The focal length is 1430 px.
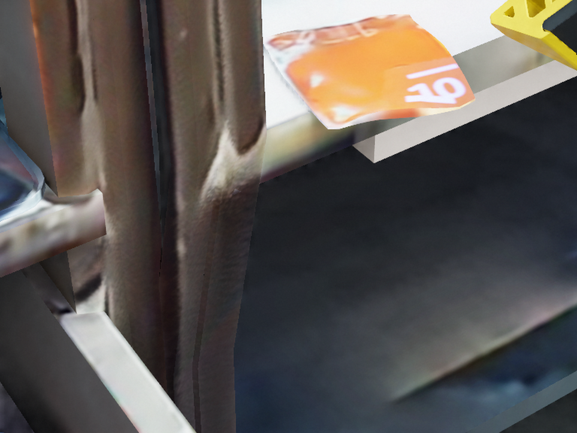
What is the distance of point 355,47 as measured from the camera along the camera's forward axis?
60.6 cm

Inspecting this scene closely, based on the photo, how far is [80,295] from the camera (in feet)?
1.856

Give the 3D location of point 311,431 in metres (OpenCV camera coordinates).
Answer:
(0.014, 0.129, 0.858)

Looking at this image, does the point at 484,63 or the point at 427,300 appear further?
the point at 427,300

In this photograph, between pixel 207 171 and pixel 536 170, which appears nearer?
pixel 207 171

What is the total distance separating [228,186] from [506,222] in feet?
1.577

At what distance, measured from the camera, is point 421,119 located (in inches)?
26.58

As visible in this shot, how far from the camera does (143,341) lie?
59.9cm

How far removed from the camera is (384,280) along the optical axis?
0.964 m

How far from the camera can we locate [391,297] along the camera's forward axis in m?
0.951

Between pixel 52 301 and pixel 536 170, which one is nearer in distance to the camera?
pixel 52 301

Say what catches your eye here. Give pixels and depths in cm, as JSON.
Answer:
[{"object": "orange packet", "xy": [374, 87], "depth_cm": 58.2}]

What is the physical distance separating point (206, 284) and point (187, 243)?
3.0 cm

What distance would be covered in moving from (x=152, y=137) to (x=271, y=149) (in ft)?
0.184

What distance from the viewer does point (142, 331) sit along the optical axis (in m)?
0.595

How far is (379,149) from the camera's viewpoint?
66.9 cm

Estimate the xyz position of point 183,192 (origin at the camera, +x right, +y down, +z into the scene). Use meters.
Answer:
(-0.041, -0.010, 0.556)

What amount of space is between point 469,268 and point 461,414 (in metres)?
0.136
